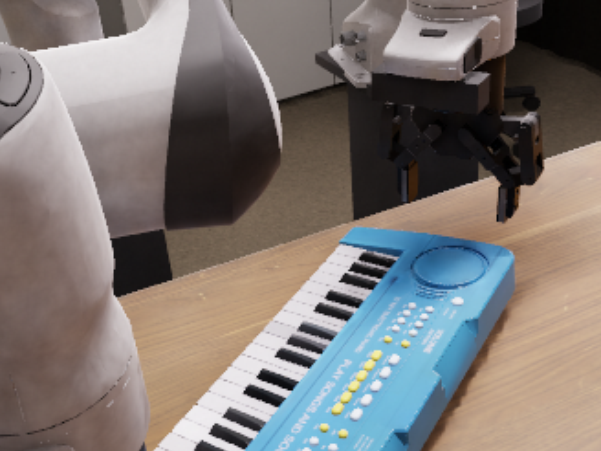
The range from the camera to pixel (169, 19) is 37.1 centimetres.
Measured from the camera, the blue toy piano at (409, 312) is 68.9 centimetres away.
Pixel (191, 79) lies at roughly 34.8 centimetres from the camera.
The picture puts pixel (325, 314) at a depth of 71.8 centimetres.
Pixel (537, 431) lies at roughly 64.4 centimetres from the camera.
